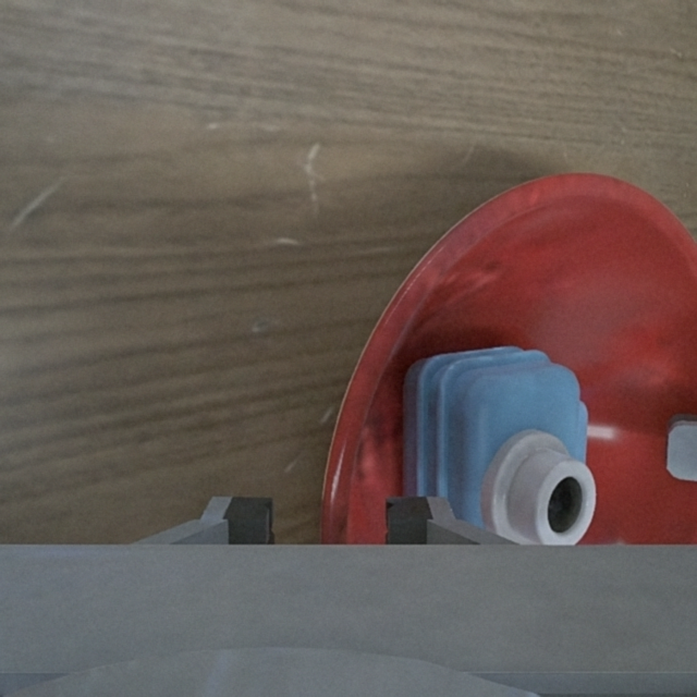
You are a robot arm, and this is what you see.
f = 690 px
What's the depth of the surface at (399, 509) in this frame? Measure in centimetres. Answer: 15.7 centimetres
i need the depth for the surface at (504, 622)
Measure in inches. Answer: 3.6 inches
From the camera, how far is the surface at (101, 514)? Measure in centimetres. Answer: 17.2 centimetres
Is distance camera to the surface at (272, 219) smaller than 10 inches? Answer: yes
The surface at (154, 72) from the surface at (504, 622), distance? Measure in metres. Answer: 0.142 metres
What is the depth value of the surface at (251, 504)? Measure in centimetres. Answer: 15.9 centimetres
